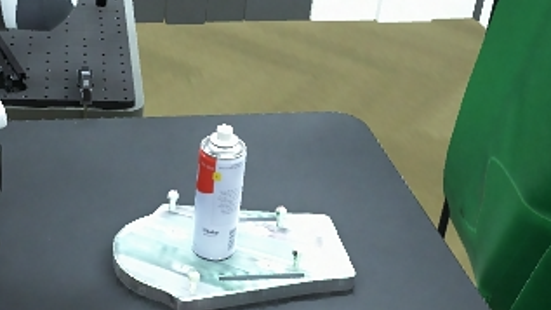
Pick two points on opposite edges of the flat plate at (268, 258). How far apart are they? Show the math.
Physical size ≈ 28.3 cm
Edges: (114, 242), (354, 279)
Size in the image = √((354 - 114)² + (279 - 242)²) = 243 px
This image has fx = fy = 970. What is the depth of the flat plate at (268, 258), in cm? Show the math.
Depth = focal length × physical size / size in the image = 970 × 28.3 / 243 = 113.0 cm
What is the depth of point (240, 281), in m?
1.10
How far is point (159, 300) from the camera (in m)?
1.10
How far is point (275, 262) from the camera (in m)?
1.14
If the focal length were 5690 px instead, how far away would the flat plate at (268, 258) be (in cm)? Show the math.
Depth = focal length × physical size / size in the image = 5690 × 28.3 / 243 = 662.7 cm
